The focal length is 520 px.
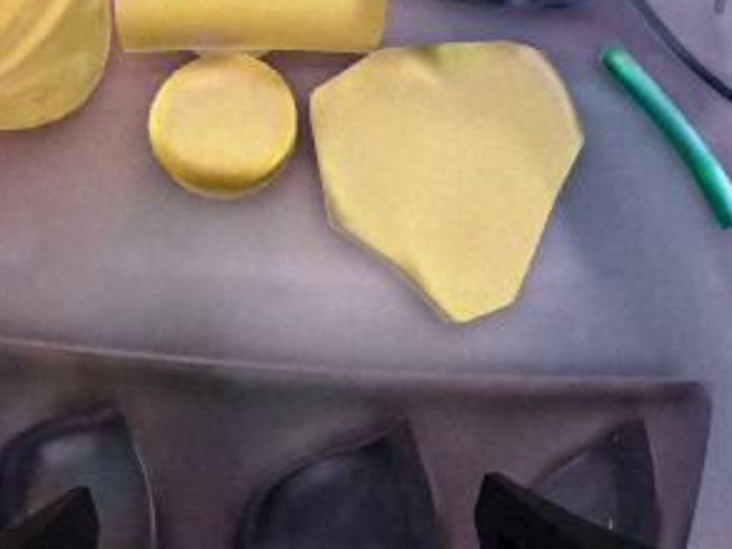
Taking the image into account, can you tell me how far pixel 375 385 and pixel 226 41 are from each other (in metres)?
0.129

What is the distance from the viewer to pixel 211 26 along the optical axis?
0.158m

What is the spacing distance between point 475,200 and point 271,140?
0.079 m

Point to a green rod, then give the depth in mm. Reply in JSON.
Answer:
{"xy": [638, 86], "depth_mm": 213}

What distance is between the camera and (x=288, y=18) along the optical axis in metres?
0.162

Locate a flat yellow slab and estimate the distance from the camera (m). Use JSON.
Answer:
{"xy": [438, 180], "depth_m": 0.191}

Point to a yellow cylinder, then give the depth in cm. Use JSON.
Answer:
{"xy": [173, 11], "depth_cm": 15.0}

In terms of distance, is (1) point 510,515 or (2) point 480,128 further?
(2) point 480,128

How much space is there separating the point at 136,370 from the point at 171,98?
103 mm

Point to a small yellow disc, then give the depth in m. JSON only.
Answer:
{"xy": [211, 116], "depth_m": 0.182}

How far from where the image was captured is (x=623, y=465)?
19.4 cm

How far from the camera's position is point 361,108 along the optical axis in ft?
0.622

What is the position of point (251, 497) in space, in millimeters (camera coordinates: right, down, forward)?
(-36, 75, 161)

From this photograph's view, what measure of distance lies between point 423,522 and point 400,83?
6.40 inches

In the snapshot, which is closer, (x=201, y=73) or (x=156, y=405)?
(x=156, y=405)

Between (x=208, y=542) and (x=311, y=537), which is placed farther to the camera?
(x=311, y=537)

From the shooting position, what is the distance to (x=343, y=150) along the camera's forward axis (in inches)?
7.38

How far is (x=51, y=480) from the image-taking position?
16.7 cm

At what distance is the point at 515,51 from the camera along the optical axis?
0.658 ft

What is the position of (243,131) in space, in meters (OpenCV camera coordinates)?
(-0.044, -0.053, 0.183)

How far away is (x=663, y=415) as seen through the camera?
18.3cm
